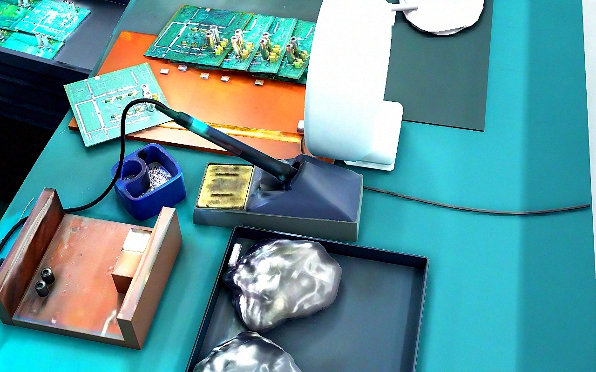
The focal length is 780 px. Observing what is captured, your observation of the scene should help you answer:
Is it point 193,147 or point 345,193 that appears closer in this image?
point 345,193

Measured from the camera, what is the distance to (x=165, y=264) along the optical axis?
0.874 m

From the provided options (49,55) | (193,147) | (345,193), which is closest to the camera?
(345,193)

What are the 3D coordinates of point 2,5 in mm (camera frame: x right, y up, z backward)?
(-691, 423, -1817)

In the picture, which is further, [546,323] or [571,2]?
[571,2]

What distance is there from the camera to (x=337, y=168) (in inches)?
36.38

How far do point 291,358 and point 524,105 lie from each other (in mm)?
501

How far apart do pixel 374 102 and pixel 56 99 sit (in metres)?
0.856

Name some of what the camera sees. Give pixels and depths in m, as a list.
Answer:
- green circuit board [186, 30]: 1.157 m
- brown fixture [72, 252]: 0.897 m
- yellow sponge [228, 179]: 0.950 m
- white fan [341, 81]: 0.835 m
- black soldering iron [274, 163]: 0.895 m

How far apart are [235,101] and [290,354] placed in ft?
1.280

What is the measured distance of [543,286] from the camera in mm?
882

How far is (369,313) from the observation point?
0.857 metres

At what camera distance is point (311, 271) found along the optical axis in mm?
851

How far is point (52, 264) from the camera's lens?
0.887m

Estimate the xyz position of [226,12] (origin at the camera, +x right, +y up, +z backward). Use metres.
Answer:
(-0.109, 0.263, -1.177)

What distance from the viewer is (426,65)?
1122 millimetres

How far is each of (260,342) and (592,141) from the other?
513 millimetres

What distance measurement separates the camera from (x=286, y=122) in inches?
40.93
